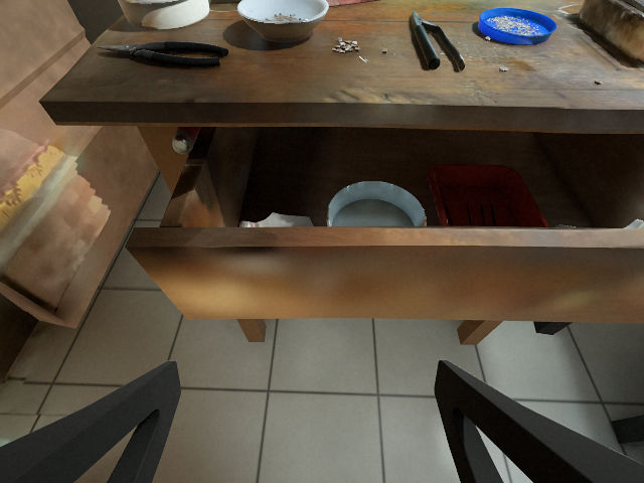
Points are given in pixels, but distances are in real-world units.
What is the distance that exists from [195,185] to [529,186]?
481mm

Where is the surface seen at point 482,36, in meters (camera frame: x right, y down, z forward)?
(0.185, -0.237, 0.368)

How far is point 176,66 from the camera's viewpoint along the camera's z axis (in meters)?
0.322

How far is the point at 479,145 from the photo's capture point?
55.4cm

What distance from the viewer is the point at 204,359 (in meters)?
0.969

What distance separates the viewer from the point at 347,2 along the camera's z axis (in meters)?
0.427

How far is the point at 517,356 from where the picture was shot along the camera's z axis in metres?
0.976

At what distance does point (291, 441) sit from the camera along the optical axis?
84.3 cm

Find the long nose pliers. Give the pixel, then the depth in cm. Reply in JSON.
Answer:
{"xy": [419, 31], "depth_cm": 35.2}

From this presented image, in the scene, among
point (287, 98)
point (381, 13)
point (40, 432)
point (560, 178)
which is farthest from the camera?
point (560, 178)

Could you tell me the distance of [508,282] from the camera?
301 mm

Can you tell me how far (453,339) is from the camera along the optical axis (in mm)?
1008

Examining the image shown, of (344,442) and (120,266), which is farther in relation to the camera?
(120,266)

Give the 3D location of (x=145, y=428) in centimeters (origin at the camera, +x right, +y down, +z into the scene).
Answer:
(-5.2, 5.5, 9.4)

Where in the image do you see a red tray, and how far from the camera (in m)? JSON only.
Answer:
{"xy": [472, 192], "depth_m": 0.480}

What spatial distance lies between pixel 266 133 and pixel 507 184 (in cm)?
40.4

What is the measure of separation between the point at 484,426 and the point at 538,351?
114.1 centimetres

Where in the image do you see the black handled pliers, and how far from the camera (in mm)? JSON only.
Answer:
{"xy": [146, 48], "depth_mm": 333}

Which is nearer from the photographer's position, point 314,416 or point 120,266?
point 314,416

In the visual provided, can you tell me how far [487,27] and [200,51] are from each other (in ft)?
1.048

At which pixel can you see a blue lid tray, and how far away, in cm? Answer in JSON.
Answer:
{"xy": [544, 28], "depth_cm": 37.6}
